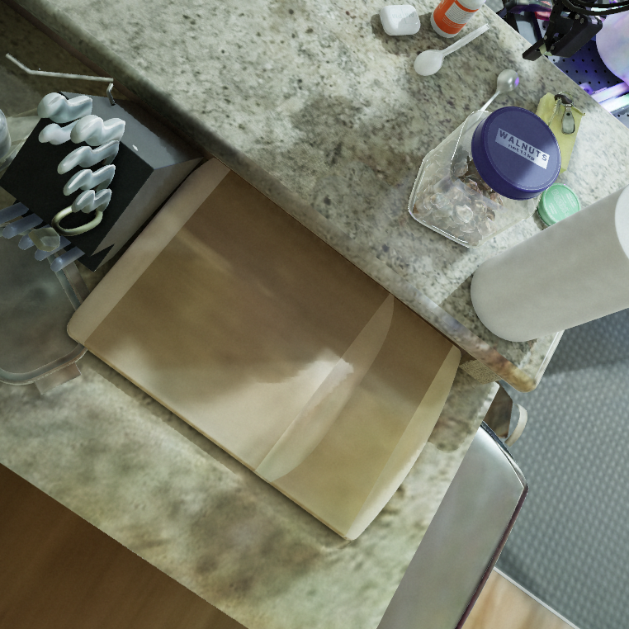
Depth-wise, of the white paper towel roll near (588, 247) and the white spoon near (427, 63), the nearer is the white paper towel roll.
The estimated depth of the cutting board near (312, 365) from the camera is 100.1 cm.
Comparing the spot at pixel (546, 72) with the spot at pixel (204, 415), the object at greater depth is the spot at pixel (546, 72).
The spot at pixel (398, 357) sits 104.9 cm from the camera.
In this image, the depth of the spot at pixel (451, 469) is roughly 105.2 cm.
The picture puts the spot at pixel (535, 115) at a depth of 88.9 cm.
